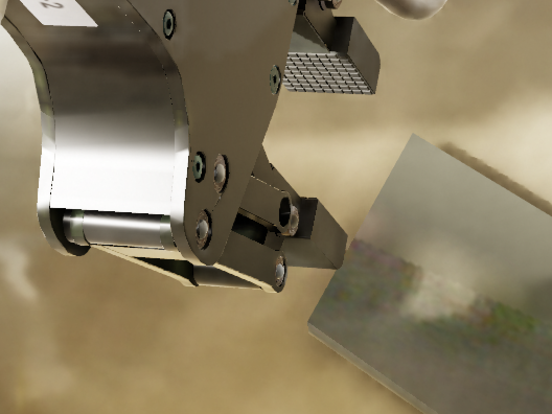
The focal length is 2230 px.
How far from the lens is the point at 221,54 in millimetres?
342

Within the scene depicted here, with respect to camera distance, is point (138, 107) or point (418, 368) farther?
point (418, 368)

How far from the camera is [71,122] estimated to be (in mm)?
340

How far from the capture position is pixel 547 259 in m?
0.467

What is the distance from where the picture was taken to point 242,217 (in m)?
0.385

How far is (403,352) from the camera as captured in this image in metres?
0.461

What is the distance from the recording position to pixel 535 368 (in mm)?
458

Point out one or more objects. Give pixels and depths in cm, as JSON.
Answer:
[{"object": "grey rectangular slab", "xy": [446, 339], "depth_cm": 46.1}]

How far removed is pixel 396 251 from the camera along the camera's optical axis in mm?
469

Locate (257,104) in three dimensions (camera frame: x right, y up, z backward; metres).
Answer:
(-0.003, 0.017, -0.357)

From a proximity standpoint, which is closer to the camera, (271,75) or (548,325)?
(271,75)

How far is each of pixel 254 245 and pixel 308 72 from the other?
2.23 inches

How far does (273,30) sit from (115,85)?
0.038m

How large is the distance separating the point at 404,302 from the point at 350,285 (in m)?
0.012

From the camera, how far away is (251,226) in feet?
1.258

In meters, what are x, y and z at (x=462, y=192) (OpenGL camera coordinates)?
(0.040, 0.003, -0.473)

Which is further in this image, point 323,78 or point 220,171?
point 323,78
